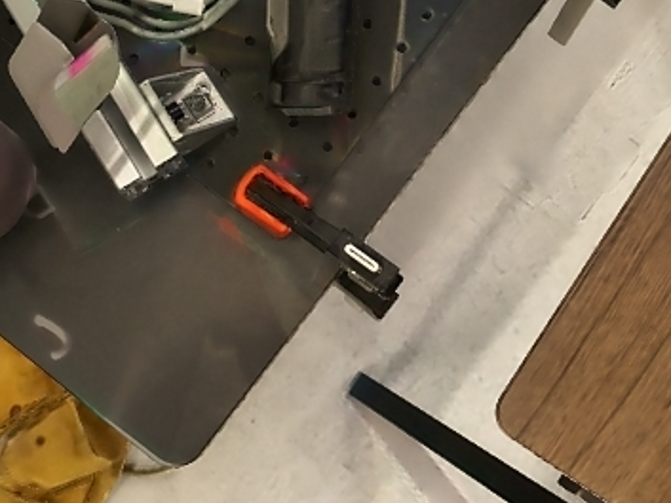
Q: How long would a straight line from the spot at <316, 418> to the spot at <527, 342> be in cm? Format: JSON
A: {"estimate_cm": 27}
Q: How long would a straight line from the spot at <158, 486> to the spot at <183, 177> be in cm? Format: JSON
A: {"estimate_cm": 76}
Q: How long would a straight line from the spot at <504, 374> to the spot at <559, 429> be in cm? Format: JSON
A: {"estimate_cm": 71}
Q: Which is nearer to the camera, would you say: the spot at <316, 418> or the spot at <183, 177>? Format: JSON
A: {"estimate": "spot at <183, 177>"}
